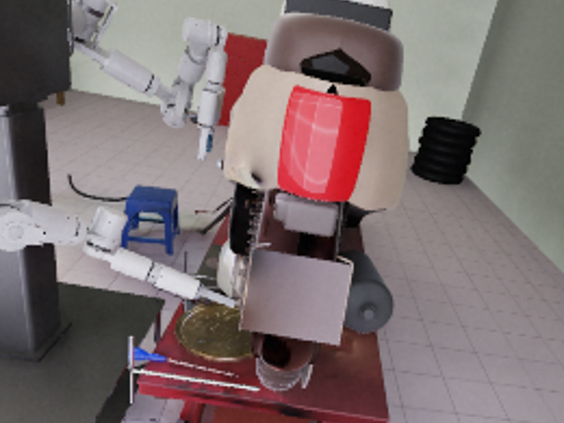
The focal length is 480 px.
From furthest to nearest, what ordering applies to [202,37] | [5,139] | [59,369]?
1. [202,37]
2. [59,369]
3. [5,139]

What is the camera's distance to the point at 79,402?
1.08 metres

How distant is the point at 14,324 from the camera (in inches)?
46.05

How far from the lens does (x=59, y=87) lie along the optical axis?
1140mm

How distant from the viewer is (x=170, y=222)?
2.38 meters

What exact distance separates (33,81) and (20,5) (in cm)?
13.6

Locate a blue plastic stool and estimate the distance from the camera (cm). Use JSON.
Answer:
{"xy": [157, 200], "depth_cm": 236.0}

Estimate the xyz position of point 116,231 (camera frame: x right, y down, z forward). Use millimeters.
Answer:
(-358, 51, 1073)

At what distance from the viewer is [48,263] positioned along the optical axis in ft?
3.98

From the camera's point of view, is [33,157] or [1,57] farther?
[33,157]

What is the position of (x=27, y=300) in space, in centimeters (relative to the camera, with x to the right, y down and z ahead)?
(-59.1, 21.6, 114.6)

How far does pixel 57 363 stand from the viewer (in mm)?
1192

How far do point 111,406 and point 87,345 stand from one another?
178 millimetres

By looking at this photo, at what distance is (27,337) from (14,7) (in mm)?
718

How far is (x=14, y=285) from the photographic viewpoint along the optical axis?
1131 millimetres

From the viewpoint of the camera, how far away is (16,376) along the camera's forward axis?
1134 mm

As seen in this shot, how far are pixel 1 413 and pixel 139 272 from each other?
16.26 inches

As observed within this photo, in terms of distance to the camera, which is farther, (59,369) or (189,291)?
(59,369)
